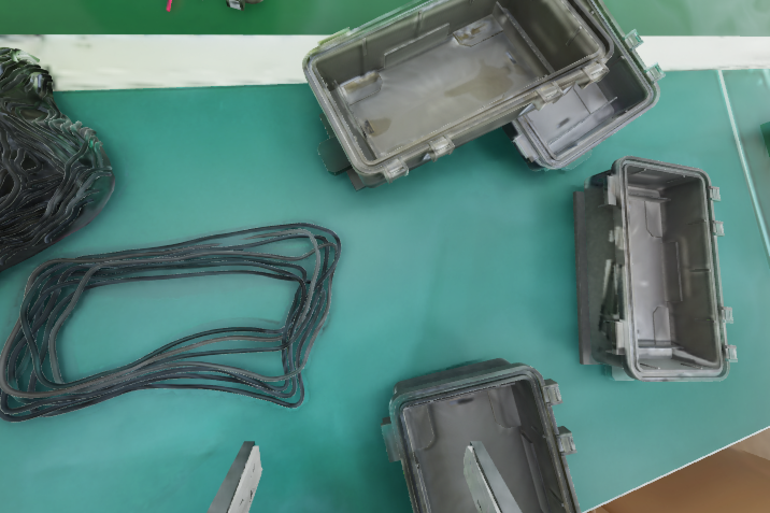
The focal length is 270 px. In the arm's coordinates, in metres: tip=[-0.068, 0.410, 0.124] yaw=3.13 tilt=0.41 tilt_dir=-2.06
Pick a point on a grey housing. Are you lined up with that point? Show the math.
Grey housing: pixel (646, 260)
Spot straight below the gripper: (336, 382)
Offset right in the picture ≈ 0.288 m
Offset up in the picture ≈ 0.095 m
Picture right, in the arm's axes = (cos(yaw), sin(yaw)) = (cos(3.13), sin(3.13)) = (-1.000, 0.012)
Picture up, in the arm's axes = (-sin(yaw), cos(yaw)) = (-0.012, -1.000)
Move = offset right · picture right + offset up · picture up = 0.288 · (-1.000, 0.012) + 0.095 · (-0.012, -1.000) = (-0.289, -0.092) m
Goal = tip + move = (-0.068, 0.410) + (-0.289, -0.092) = (-0.357, 0.318) m
Distance to move = √((-0.289)² + (-0.092)²) = 0.303 m
Lined up (within 0.02 m)? 0.303 ≥ 0.02, so no
